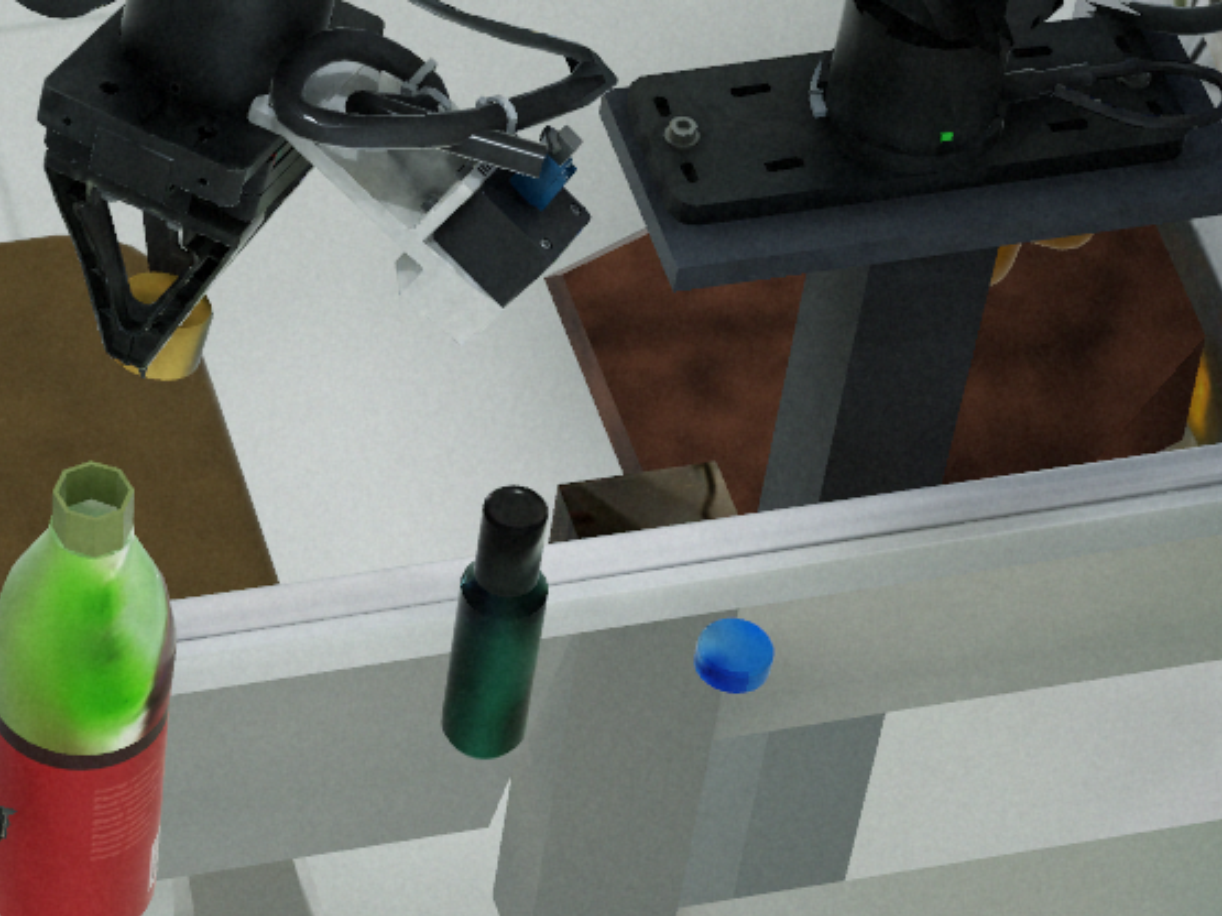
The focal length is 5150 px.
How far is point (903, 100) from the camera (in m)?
1.852
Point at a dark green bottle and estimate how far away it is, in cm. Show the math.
Pixel: (481, 723)
Endpoints: (449, 655), (537, 669)
Apparent size = sqrt((537 - 449)^2 + (669 - 655)^2) = 89 px
Physical size: about 2.9 cm
Depth = focal length * physical size / apparent size = 5150 * 2.9 / 89 = 167.8 cm
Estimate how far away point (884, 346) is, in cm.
194.4
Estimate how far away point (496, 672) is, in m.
1.668
